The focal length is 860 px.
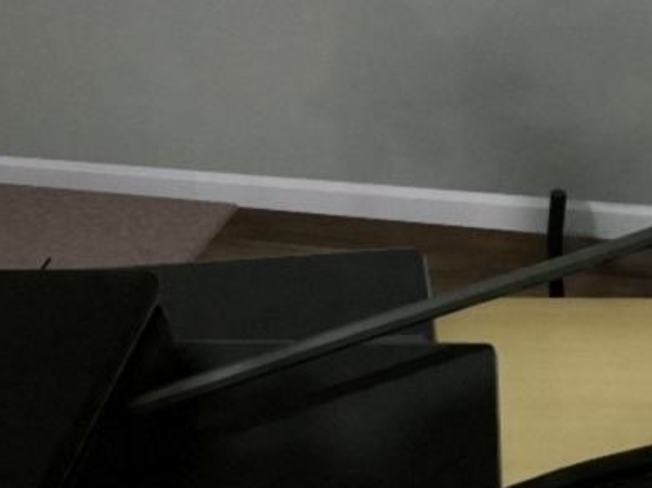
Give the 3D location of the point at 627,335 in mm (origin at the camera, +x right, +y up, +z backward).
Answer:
(118, -36, -329)

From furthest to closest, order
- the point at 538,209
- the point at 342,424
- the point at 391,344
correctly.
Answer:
the point at 538,209 > the point at 391,344 > the point at 342,424

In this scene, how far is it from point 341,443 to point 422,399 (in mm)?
21

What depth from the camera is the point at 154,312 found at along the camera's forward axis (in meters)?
0.194

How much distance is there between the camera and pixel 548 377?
312 mm

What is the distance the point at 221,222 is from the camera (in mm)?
1930

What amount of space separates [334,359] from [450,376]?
28 millimetres

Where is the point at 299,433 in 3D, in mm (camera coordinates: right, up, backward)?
(-5, -40, -181)

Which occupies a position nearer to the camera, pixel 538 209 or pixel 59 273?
pixel 59 273

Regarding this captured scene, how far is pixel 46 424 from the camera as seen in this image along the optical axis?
0.150 meters

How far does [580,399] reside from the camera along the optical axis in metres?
0.301

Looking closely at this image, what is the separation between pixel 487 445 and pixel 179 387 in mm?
63

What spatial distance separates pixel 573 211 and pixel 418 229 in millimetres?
325

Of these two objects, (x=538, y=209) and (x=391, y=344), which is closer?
(x=391, y=344)

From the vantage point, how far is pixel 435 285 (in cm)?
164.5

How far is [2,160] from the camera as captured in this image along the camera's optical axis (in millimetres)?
2177

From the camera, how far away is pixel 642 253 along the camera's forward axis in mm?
1661

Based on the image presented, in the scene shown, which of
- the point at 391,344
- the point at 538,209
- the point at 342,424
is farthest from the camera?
the point at 538,209

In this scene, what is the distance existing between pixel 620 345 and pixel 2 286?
228 mm

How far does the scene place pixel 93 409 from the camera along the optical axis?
0.158 m

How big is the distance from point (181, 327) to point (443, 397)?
0.458ft

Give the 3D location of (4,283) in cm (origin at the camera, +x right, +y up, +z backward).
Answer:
(-6.9, -0.9, -19.1)
